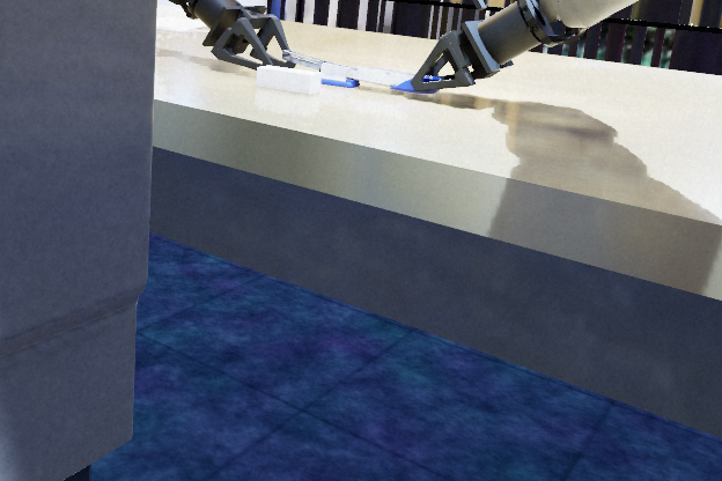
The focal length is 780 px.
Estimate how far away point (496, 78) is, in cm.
125.1
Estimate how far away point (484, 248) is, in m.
1.260
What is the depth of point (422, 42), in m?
1.835
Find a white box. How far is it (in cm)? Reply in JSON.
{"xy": [274, 76], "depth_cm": 95.1}
